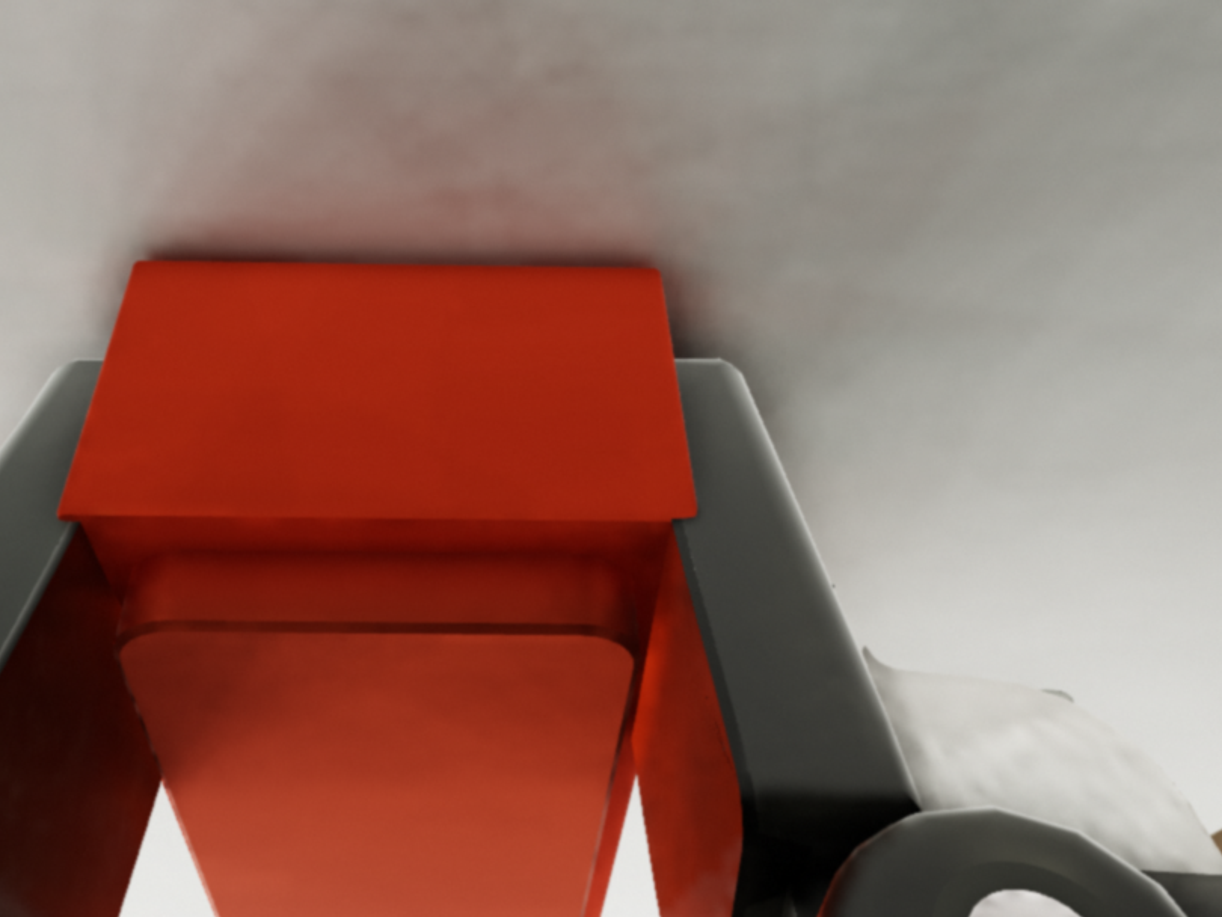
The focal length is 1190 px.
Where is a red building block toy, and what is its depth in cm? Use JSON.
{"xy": [380, 451], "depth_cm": 6.2}
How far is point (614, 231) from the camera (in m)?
0.071
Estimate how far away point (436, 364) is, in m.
0.066
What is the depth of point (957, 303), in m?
0.075
